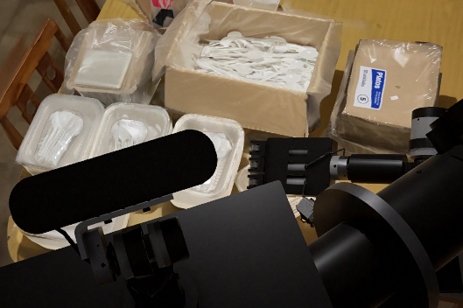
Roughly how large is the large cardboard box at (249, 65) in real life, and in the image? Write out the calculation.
True span ~ 38.3 cm
Edges: (155, 46), (331, 82)
Apparent span = sqrt((331 - 155)**2 + (82 - 46)**2) = 180 px
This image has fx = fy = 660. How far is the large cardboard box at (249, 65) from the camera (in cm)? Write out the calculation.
Depth = focal length * true span / apparent span = 660 * 38.3 / 180 = 140.4 cm
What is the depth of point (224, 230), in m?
0.631
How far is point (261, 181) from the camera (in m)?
1.178
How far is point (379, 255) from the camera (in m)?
0.655
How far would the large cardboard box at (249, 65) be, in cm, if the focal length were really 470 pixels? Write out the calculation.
Depth = focal length * true span / apparent span = 470 * 38.3 / 180 = 100.0 cm
